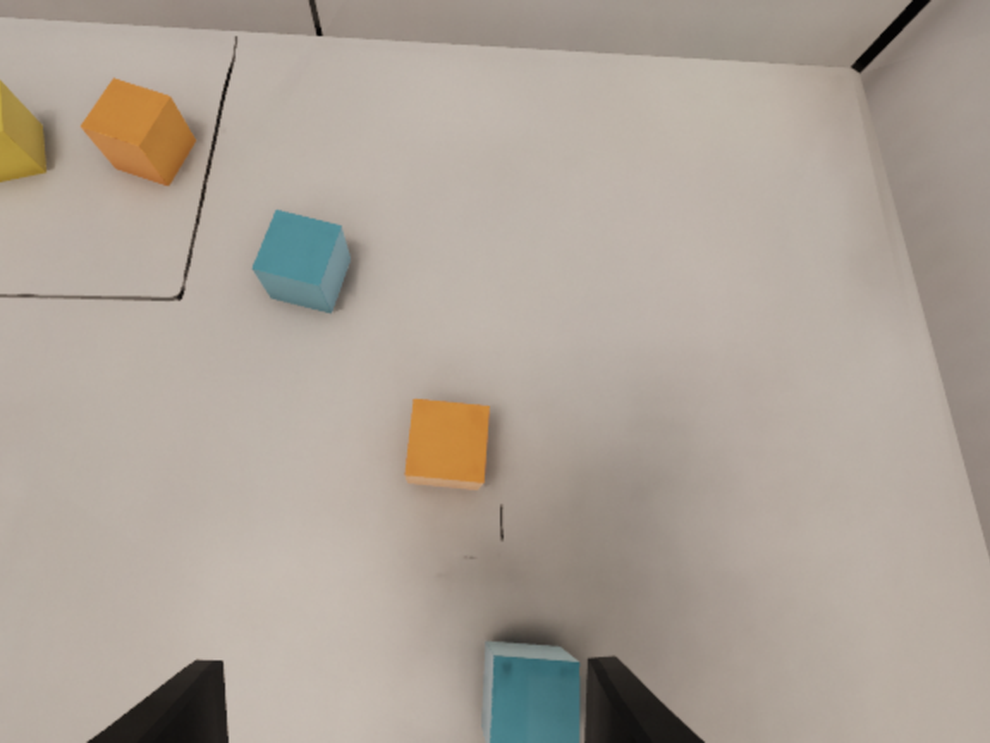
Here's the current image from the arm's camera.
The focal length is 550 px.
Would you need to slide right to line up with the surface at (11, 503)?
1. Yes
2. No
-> 2
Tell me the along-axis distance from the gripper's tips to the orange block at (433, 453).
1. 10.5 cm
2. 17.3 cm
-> 2
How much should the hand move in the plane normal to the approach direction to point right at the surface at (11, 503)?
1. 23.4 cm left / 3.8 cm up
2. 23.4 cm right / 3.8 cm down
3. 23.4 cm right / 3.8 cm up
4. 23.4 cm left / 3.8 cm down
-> 4
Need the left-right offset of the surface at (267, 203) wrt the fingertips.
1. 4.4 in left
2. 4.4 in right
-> 1
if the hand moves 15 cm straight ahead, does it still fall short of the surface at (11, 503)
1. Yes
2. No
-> 1
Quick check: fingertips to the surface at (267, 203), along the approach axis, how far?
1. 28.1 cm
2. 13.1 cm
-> 1
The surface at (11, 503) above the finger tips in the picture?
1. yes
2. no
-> 1
